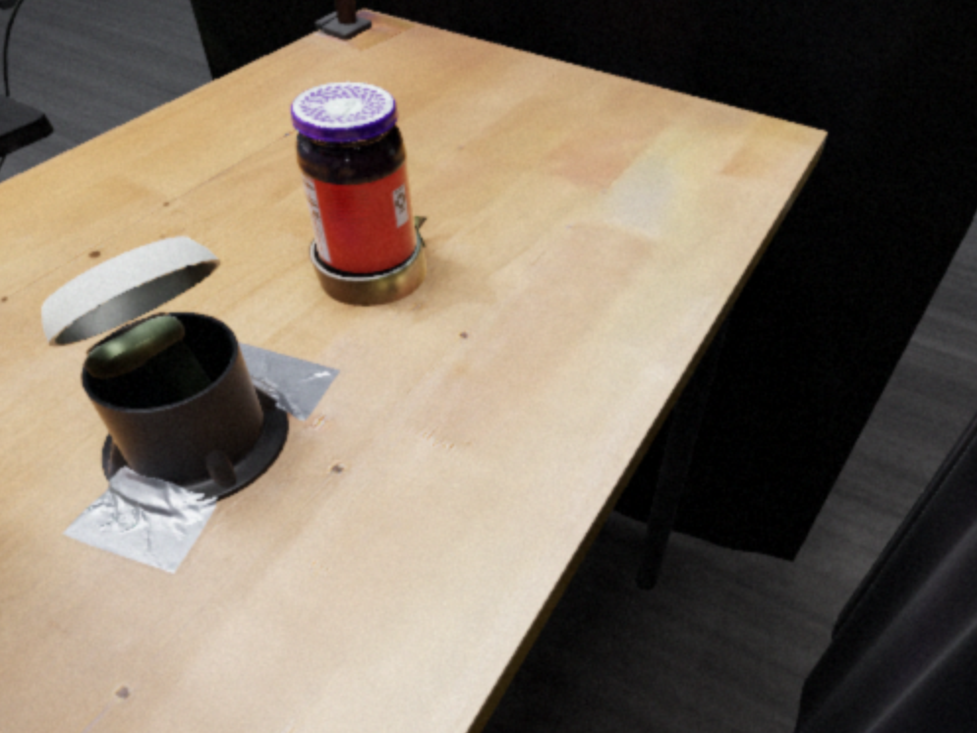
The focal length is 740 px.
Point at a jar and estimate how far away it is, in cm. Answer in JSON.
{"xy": [343, 197], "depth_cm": 47.9}
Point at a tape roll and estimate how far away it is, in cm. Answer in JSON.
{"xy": [372, 295], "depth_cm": 53.1}
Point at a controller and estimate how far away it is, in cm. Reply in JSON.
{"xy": [114, 283], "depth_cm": 33.1}
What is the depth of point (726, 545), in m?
1.41
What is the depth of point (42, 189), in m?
0.62
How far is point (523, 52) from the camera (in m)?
0.86
